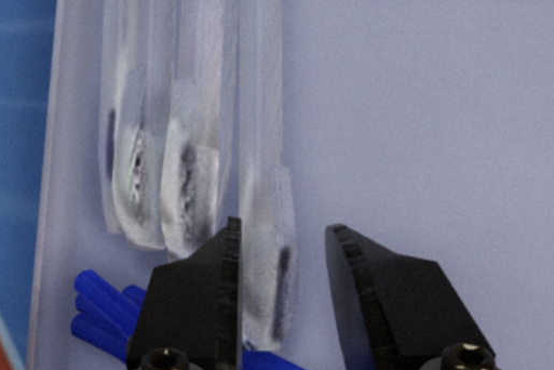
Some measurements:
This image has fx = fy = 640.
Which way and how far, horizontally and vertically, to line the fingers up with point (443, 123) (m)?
0.038 m right / 0.018 m up.
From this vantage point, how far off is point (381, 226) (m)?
About 0.147 m.
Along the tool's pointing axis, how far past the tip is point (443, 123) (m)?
About 0.028 m.
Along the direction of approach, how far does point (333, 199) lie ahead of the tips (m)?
About 0.017 m.
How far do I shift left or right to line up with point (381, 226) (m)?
0.024 m right.
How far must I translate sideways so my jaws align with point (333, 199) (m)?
0.012 m right.
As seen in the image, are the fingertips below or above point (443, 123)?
Below.
